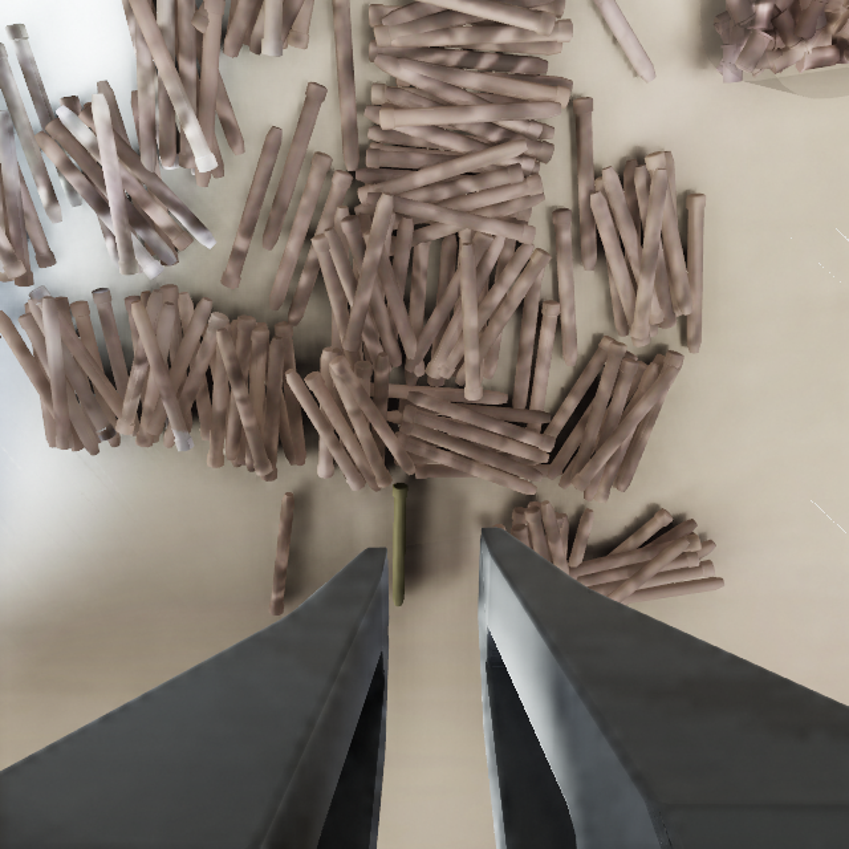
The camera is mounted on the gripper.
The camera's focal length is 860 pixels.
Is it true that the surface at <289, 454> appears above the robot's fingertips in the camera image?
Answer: yes
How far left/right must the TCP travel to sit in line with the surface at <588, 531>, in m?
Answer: right: 0.022 metres
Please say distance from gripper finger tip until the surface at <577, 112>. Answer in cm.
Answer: about 6.2 centimetres
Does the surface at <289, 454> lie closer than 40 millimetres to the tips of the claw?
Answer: yes
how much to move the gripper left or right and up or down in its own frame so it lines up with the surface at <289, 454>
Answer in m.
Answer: left: 0.019 metres, then up: 0.016 metres
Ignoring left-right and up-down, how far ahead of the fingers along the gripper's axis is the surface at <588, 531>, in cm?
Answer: about 0.5 centimetres
